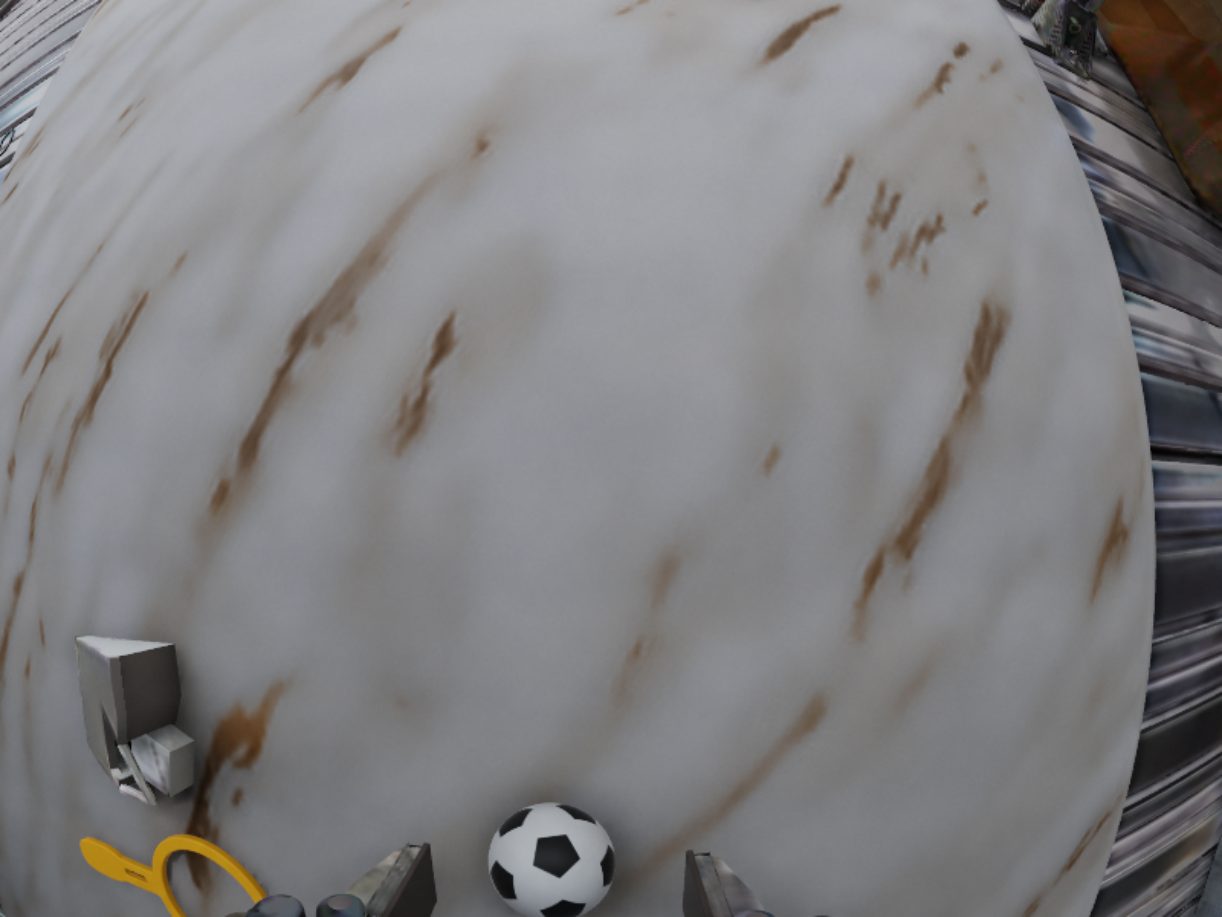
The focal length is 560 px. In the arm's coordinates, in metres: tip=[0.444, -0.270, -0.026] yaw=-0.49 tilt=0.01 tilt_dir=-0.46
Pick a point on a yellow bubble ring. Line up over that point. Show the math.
Yellow bubble ring: pixel (109, 856)
Spot straight below the gripper: (562, 832)
Error right in the image ~ -0.194 m
Error up in the image ~ -0.053 m
Image right, in the arm's axes = (cos(yaw), sin(yaw)) = (cos(-0.49), sin(-0.49)) = (0.882, -0.471)
Image up, in the arm's axes = (-sin(yaw), cos(yaw)) = (0.471, 0.882)
Move = error right * image right + error up * image up = -0.194 * (0.882, -0.471) + (-0.053) * (0.471, 0.882) = (-0.196, 0.045) m
Target = tip + move = (0.444, -0.270) + (-0.196, 0.045) = (0.248, -0.225) m
Length of the move = sqrt((-0.196)**2 + 0.045**2) = 0.201 m
Lined up before moving (within 0.02 m)? 0.201 >= 0.02, so no
